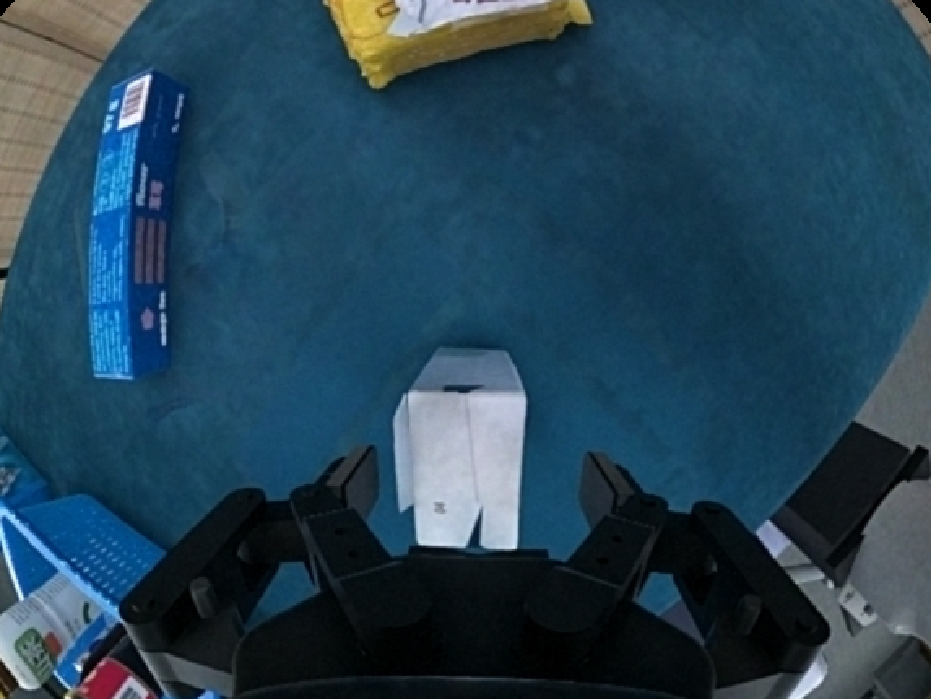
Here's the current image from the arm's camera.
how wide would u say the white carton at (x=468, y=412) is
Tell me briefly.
I'd put it at 44 mm.
